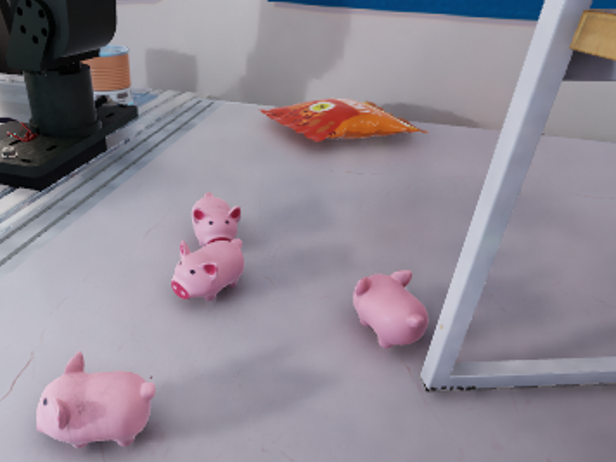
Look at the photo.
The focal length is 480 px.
> what is distance of the spot at (376, 4) to the camera
[a] 1994 millimeters
[b] 1176 millimeters
[c] 3383 millimeters
[d] 693 millimeters
d
> what is distance of the pink plastic toy at pixel (390, 305) to the camera
[a] 369 millimeters
[b] 749 millimeters
[c] 259 millimeters
[d] 526 millimeters
c
> Tell me how far into the scene the packet at pixel (357, 120) sits, measured from the camera.
[a] 1010 millimeters
[b] 314 millimeters
[c] 563 millimeters
c
> Estimate the distance that separates the packet at pixel (357, 120) and the pink plastic toy at pixel (390, 305).
[a] 187 millimeters
[b] 56 millimeters
[c] 102 millimeters
[d] 343 millimeters
d
